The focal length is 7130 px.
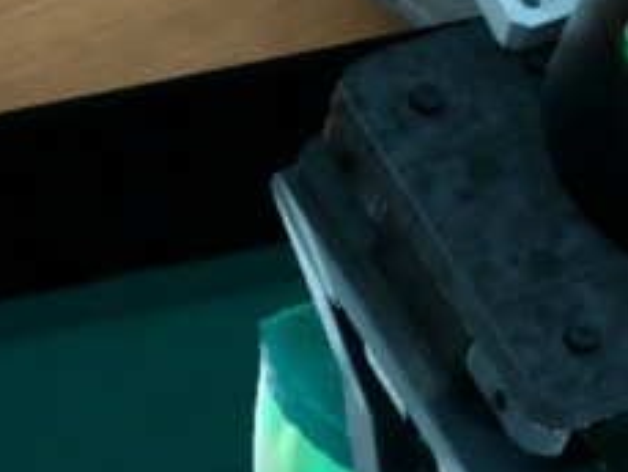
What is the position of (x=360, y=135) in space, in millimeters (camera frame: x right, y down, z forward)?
(7, -15, 1045)

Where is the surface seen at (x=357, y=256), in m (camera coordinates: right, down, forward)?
(0.006, 0.003, 1.056)

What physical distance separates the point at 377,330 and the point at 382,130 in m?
0.032

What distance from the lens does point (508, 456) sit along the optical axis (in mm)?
1049

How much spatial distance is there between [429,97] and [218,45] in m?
0.250

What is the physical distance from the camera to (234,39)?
51.10 inches

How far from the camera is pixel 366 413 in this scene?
1100 millimetres

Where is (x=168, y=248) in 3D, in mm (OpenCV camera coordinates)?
(-25, 2, 1209)

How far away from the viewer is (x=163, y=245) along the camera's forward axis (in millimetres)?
1209

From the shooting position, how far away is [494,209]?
3.413ft

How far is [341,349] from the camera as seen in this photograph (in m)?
1.091

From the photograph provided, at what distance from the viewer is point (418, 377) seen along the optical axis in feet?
3.447

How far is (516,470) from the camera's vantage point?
1.048m

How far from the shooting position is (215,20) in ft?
4.278
